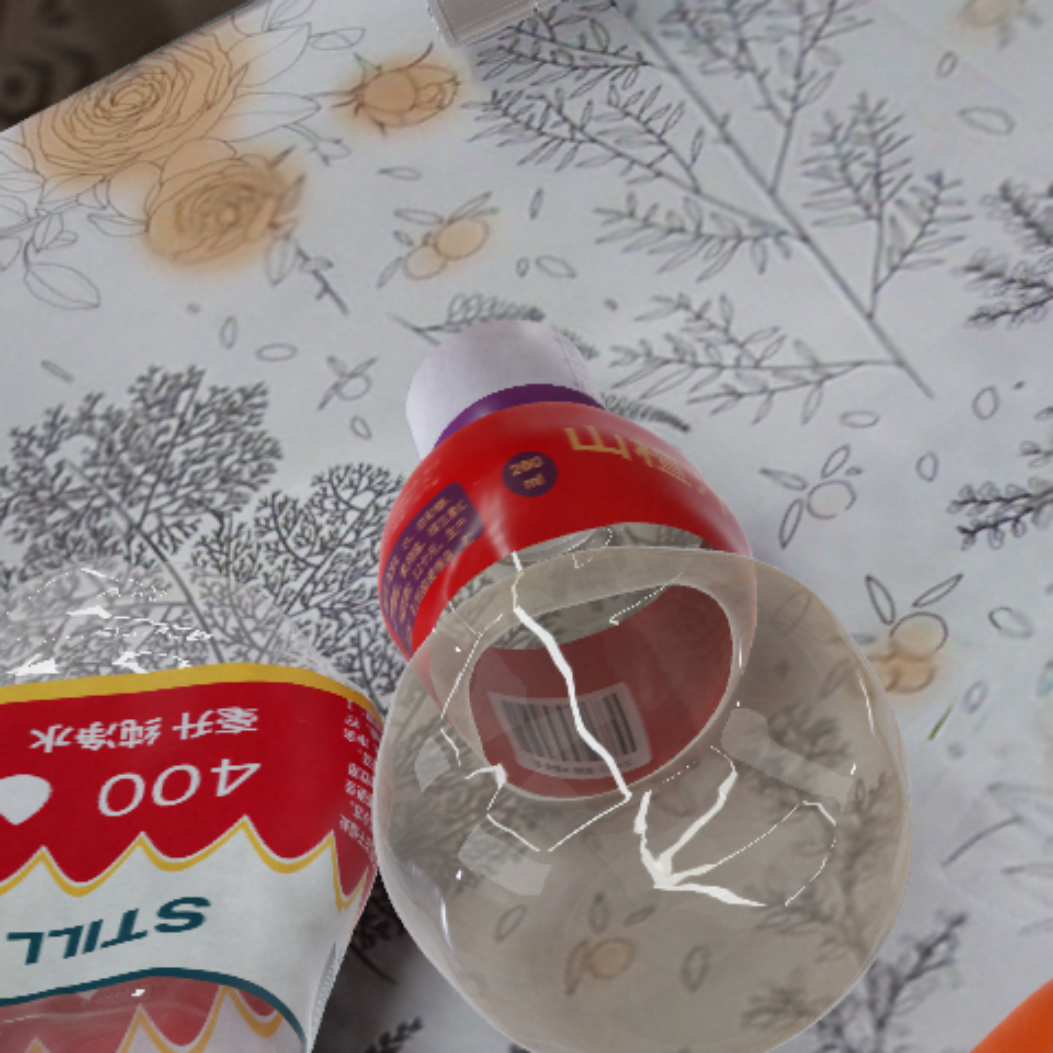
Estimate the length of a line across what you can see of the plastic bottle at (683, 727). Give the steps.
Physical span ≈ 7.2 cm
Edge pixels: (384, 727), (898, 727)
Span in the image = 898 - 384 = 514 px
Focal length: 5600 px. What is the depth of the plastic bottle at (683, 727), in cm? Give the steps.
Depth = focal length · physical span / span in the image = 5600 · 7.2 / 514 = 78.4 cm
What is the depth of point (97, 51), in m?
1.120
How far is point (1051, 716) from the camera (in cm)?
83.5
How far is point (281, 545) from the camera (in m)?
0.924
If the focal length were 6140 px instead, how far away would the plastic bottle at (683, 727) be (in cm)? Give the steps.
Depth = focal length · physical span / span in the image = 6140 · 7.2 / 514 = 86.0 cm
